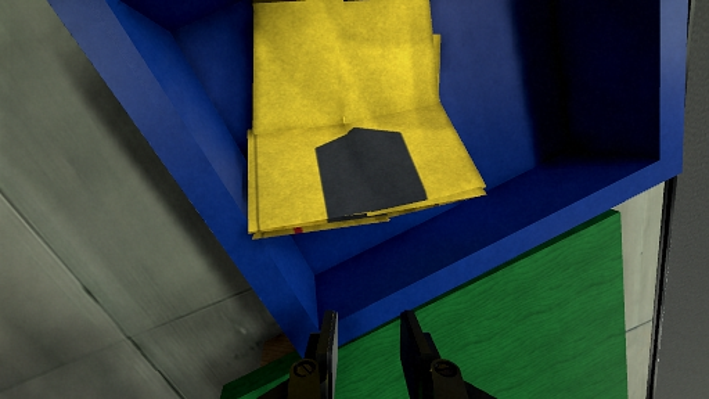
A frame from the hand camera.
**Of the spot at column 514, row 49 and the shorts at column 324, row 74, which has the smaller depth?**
The shorts at column 324, row 74, I think.

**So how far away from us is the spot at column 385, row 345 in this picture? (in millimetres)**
224 mm or so.

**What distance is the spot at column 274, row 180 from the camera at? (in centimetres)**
Maybe 17.8 cm.

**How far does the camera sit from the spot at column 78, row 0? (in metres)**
The depth is 0.122 m.

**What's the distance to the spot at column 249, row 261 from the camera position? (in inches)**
Estimated at 6.9 in.

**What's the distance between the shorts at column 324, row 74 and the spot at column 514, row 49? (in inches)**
That's roughly 6.9 in.

